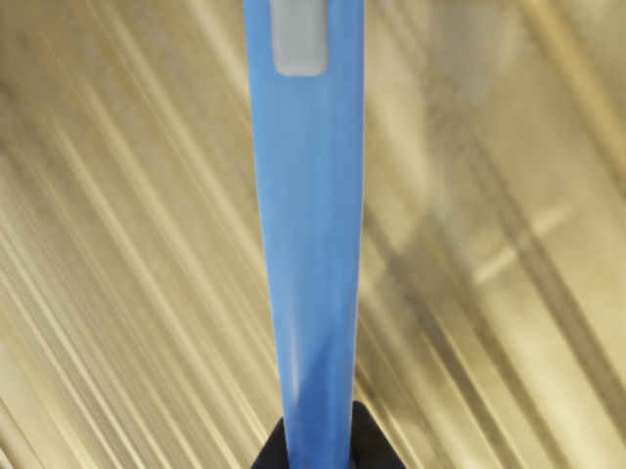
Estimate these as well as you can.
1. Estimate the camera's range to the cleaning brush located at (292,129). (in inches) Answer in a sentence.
The z-distance from the camera to the cleaning brush located at (292,129) is 2.4 inches.
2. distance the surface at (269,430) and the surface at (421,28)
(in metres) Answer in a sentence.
The surface at (269,430) and the surface at (421,28) are 0.107 metres apart.
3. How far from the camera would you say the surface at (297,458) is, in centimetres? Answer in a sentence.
The surface at (297,458) lies at roughly 8.1 centimetres from the camera.
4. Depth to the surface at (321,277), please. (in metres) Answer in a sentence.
Seen from the camera, the surface at (321,277) lies at a depth of 0.068 metres.
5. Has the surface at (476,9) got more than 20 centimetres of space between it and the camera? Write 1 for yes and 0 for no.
0
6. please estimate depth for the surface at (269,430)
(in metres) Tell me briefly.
The surface at (269,430) sits 0.149 metres from the camera.
